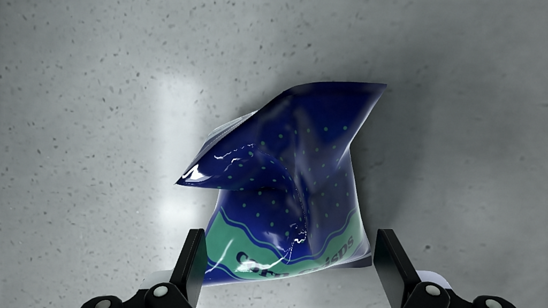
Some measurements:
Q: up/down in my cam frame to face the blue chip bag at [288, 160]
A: up
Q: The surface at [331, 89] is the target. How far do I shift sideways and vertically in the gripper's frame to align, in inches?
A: right: 0.9 inches, up: 2.7 inches
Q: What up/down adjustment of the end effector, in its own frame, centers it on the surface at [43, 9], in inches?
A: up: 4.3 inches
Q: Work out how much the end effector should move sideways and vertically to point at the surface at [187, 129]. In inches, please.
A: left: 2.8 inches, up: 1.2 inches
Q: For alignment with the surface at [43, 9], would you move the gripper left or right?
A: left
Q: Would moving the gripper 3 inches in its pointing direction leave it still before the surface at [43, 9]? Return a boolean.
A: true
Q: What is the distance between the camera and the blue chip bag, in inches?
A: 6.9 inches
